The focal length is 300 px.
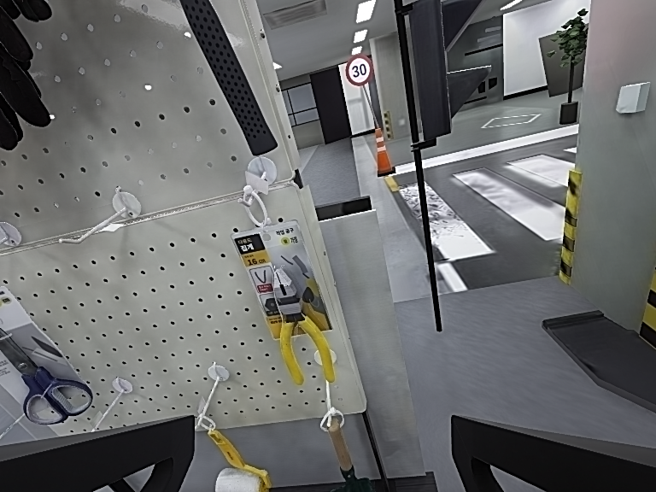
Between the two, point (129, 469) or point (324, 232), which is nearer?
point (129, 469)

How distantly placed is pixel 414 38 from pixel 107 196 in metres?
1.47

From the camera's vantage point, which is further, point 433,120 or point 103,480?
point 433,120

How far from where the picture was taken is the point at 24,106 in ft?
0.75

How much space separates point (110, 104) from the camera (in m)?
0.32

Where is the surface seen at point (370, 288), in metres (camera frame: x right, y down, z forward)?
(0.061, 0.061, 0.437)

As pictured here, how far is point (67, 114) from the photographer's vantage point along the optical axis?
32.1cm

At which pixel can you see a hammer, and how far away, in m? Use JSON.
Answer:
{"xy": [219, 55], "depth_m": 0.223}

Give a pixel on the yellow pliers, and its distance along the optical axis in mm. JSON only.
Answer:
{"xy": [300, 292], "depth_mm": 316}

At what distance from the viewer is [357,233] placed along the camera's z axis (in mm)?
401

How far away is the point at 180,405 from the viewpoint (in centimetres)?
52.2

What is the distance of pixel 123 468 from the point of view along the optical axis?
71mm

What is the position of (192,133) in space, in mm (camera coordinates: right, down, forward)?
(-145, -120, 325)

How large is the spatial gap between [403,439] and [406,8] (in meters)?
1.58

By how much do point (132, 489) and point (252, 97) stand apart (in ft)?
3.01

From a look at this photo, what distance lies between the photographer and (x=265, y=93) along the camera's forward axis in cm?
30.6

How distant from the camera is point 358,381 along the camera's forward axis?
478 millimetres

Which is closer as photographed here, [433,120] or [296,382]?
[296,382]

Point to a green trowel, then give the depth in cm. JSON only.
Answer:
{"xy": [353, 485], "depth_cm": 44.6}

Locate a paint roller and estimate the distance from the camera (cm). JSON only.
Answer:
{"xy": [248, 479], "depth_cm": 47.0}

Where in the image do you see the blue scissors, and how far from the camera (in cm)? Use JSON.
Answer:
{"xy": [37, 385], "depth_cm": 38.4}
